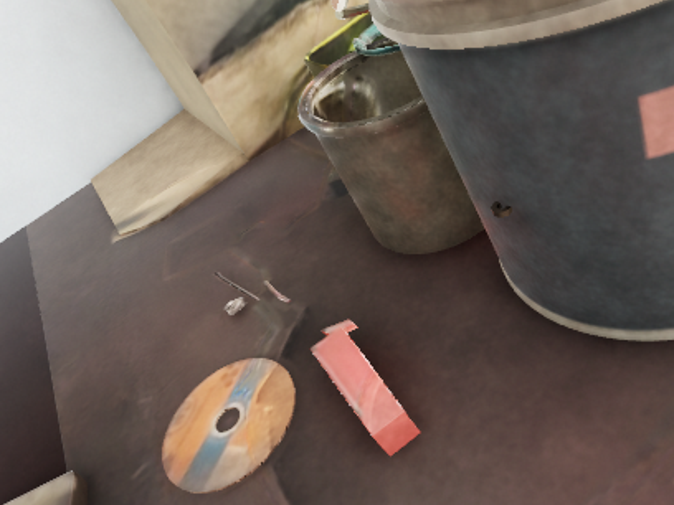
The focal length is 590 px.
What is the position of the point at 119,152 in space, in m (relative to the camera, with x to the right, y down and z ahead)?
(-0.279, -0.128, 0.792)

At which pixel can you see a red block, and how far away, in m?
(342, 367), 0.324 m

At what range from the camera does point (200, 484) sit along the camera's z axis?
337 mm

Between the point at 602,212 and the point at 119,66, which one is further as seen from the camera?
the point at 119,66

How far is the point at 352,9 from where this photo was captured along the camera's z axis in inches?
11.02

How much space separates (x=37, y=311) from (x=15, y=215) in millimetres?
233

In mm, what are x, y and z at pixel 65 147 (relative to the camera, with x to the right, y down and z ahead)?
(-334, -129, 761)

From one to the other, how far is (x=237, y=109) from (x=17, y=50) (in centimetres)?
29.8

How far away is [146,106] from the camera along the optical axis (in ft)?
2.575

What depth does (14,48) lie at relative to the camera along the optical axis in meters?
0.698

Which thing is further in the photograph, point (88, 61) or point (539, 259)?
point (88, 61)

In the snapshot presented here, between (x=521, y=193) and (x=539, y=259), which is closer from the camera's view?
(x=521, y=193)

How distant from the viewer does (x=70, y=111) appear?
74.8 centimetres

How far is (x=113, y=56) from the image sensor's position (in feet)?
2.448

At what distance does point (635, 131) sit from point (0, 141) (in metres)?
0.727

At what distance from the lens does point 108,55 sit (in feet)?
2.438

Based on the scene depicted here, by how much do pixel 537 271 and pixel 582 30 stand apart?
13.2 cm

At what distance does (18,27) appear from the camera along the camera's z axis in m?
0.693
